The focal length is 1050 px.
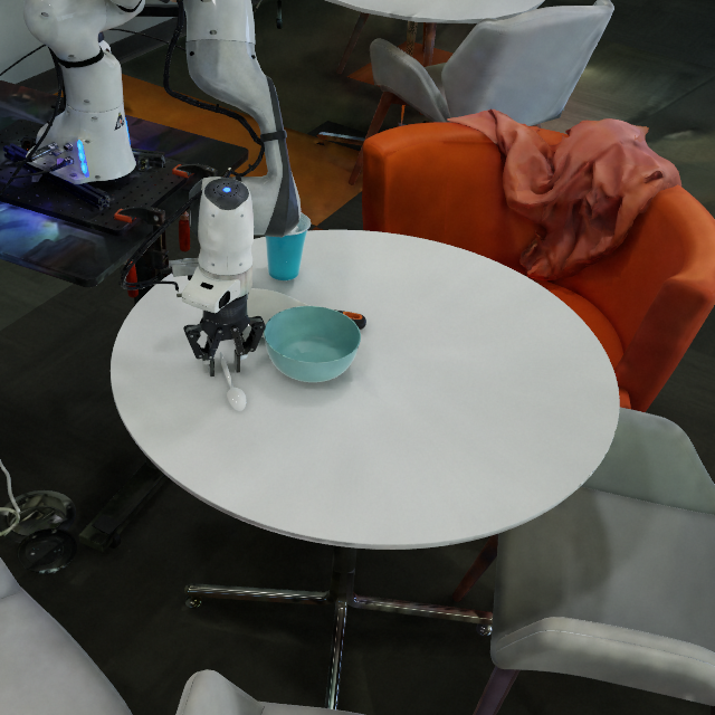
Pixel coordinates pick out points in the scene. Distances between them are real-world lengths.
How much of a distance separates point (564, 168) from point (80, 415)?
1428 mm

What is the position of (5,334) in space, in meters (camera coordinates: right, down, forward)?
(-1.041, -0.068, 3.097)

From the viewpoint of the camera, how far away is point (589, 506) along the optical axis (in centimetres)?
204.6

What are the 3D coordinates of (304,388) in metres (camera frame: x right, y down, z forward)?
(-0.092, 0.053, 1.820)

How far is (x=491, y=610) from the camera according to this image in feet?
7.915

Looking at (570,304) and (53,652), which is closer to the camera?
(53,652)

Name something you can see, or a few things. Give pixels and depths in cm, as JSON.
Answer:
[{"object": "teal bowl", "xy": [287, 333], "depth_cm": 190.4}, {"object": "white plastic spoon", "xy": [235, 398], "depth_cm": 176.0}, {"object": "grey chair", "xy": [507, 56], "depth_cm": 325.3}, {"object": "blue cup", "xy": [280, 256], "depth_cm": 204.4}, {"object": "pink cloth", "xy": [587, 217], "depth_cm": 259.5}]

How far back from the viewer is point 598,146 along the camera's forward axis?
254.4 centimetres

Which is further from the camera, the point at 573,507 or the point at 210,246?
the point at 573,507

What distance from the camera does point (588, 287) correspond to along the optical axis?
2.679 metres

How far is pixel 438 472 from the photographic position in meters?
1.677

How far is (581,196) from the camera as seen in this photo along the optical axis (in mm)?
2587

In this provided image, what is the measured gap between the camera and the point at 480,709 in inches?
73.92

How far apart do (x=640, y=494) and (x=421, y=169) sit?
3.295ft

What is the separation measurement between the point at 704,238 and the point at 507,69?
3.941ft

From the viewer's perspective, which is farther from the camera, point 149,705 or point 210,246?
point 149,705

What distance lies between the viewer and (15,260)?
6.405ft

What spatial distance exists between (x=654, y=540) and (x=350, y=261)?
0.812m
